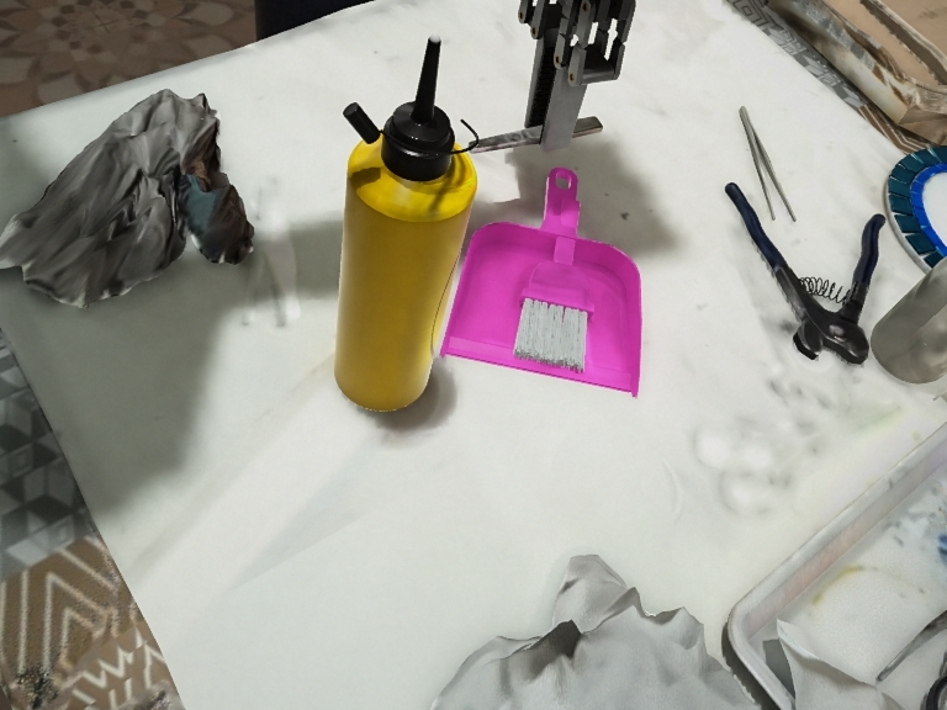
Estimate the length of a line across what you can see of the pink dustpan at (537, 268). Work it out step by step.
Real size ≈ 12.7 cm
Opposite edges: (466, 254), (640, 290)
Apparent size = √((640 − 466)² + (290 − 254)²) = 178 px
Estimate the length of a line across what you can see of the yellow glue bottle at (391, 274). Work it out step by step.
Real size ≈ 5.9 cm
Opposite edges: (340, 263), (451, 288)
Apparent size = √((451 − 340)² + (288 − 263)²) = 114 px
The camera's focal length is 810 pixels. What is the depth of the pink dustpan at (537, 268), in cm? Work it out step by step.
Distance = focal length × real size ÷ apparent size = 810 × 12.7 ÷ 178 = 57.8 cm
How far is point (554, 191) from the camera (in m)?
0.606
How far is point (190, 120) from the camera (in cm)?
55.8
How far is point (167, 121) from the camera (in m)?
0.553
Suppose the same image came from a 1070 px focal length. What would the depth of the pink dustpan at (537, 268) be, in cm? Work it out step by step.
Distance = focal length × real size ÷ apparent size = 1070 × 12.7 ÷ 178 = 76.3 cm
